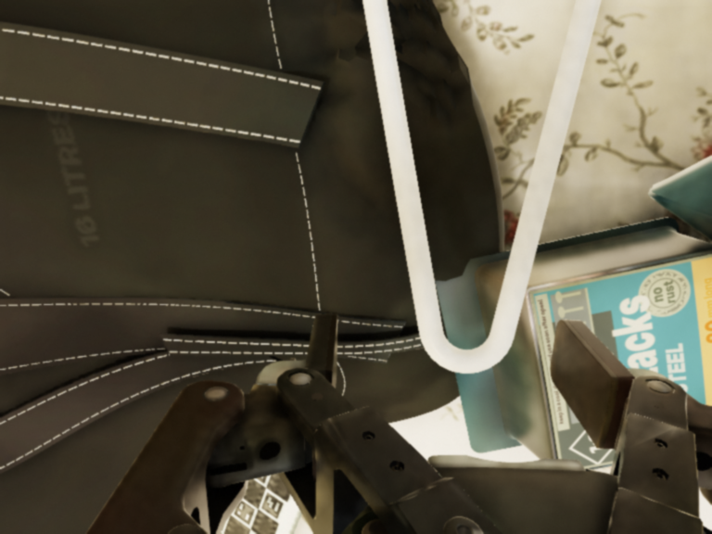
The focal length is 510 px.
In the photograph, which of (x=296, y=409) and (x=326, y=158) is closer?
(x=296, y=409)

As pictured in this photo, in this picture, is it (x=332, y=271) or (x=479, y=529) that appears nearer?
(x=479, y=529)

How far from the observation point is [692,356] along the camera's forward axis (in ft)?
0.665

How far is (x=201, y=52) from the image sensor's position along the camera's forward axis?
0.220 metres

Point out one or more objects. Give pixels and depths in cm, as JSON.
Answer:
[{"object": "white hanger", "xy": [397, 159], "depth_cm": 18.1}]

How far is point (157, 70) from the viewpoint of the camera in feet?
0.719

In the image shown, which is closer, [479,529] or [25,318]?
[479,529]

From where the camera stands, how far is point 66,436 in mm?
258

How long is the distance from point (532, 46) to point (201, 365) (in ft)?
0.738

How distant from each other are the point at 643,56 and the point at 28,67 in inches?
10.43

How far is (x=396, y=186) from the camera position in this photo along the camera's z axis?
0.183 metres

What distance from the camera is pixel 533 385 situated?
21.2cm

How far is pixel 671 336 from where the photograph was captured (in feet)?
0.658

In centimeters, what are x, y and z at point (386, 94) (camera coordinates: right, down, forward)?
(1.1, -6.1, 18.1)

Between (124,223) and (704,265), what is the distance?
24.3 centimetres

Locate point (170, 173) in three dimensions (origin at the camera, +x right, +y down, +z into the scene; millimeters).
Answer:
(-84, -42, 229)

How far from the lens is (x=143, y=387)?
0.850 feet

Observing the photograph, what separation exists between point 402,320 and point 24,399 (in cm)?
19.1
